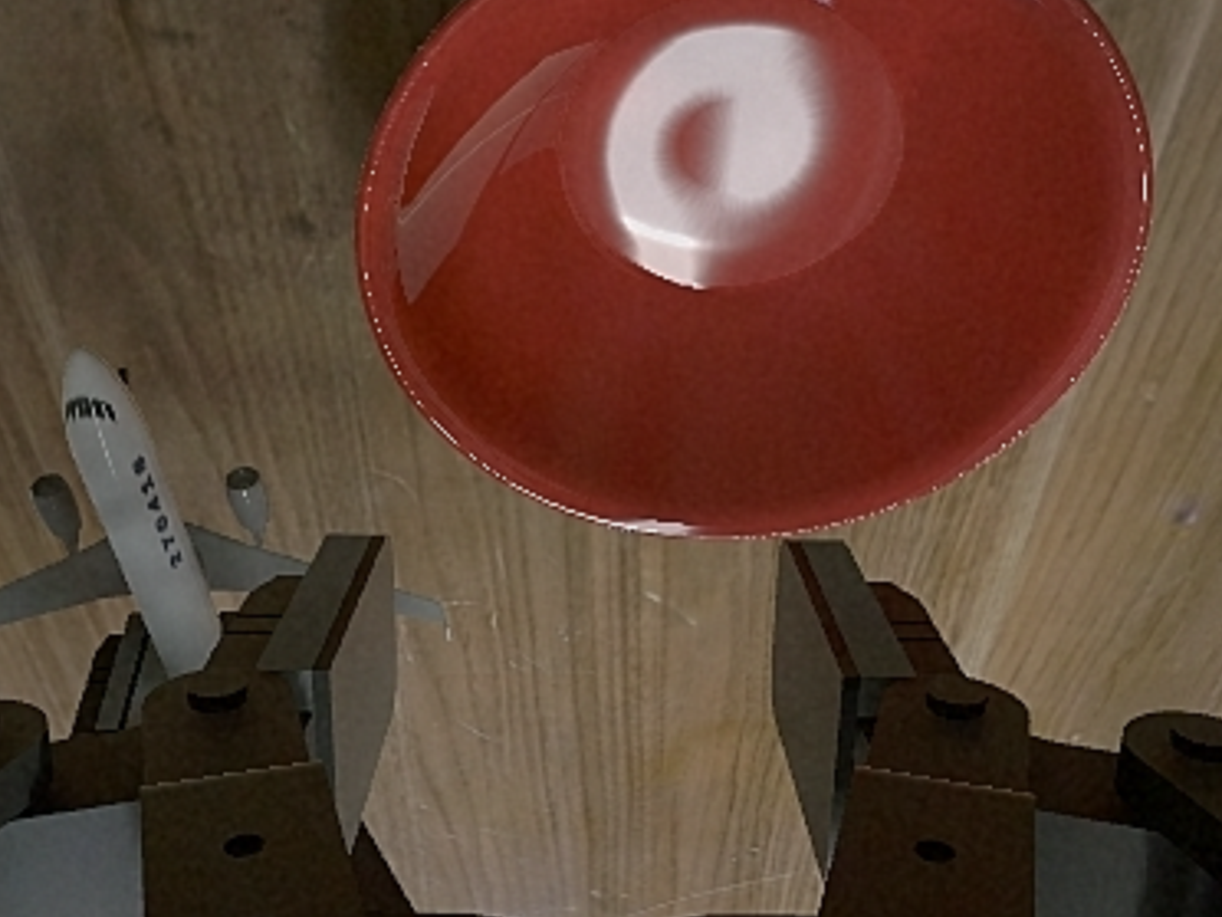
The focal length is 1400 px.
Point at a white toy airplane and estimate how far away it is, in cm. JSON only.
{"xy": [129, 547], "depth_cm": 29.9}
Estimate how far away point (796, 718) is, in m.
0.146
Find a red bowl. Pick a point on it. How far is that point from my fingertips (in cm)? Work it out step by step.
Where the fingertips would meet: pixel (585, 633), depth ≈ 15.6 cm
Red bowl: pixel (773, 188), depth ≈ 33.9 cm
Forward = object depth - fingertip depth = 33.9 - 15.6 = 18.3 cm
Right of the fingertips ≈ 4.3 cm
Down from the fingertips ≈ -9.0 cm
Straight-line distance = √(forward² + right² + down²) = √(18.3² + 4.3² + (-9.0)²) = 20.8 cm
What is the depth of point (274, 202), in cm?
34.7
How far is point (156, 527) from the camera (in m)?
0.298
